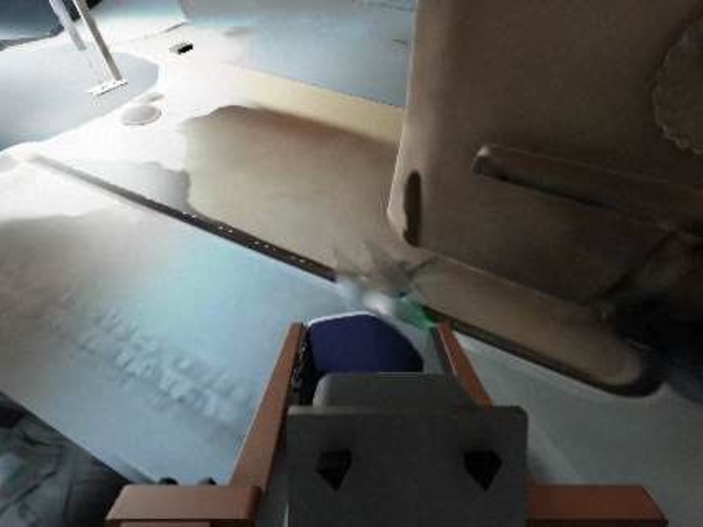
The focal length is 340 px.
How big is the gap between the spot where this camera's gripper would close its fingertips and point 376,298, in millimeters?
50

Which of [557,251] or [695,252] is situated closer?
[695,252]

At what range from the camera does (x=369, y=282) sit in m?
0.181

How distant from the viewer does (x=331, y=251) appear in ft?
0.637

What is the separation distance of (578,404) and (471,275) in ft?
0.240

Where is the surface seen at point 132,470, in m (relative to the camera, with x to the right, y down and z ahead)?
(-0.082, 0.077, 0.129)

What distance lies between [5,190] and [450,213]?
0.277 meters

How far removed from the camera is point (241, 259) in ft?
0.626

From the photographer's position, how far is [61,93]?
10.86 inches

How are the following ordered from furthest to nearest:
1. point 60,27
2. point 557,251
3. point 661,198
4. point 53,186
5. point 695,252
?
point 60,27 > point 53,186 > point 557,251 > point 695,252 > point 661,198

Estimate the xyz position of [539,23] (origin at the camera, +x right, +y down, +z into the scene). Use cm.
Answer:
(5.7, -7.3, 10.5)

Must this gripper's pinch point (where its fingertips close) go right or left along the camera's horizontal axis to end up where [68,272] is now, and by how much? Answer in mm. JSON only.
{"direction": "left", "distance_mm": 157}

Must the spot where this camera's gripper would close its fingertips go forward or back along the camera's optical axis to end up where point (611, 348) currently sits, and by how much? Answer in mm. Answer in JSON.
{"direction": "forward", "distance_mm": 31}

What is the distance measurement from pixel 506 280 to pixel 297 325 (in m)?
0.119

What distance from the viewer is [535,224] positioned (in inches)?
6.04

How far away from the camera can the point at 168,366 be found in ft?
0.503

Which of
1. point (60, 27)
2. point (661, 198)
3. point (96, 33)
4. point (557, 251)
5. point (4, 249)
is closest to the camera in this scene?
point (661, 198)

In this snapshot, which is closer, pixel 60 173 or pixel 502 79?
pixel 502 79

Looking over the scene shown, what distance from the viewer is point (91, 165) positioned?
0.780ft

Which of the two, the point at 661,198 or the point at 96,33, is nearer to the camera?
the point at 661,198

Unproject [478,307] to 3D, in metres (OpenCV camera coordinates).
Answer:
(0.064, 0.022, 0.173)

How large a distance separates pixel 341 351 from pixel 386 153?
0.167 m

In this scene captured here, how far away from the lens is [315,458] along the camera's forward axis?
0.039m

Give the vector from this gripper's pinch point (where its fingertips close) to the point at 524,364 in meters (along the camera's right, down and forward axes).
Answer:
(0.072, 0.012, 0.027)

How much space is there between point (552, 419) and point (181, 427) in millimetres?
151

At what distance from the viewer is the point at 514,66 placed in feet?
0.379

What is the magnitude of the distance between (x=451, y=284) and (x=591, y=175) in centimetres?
8.4
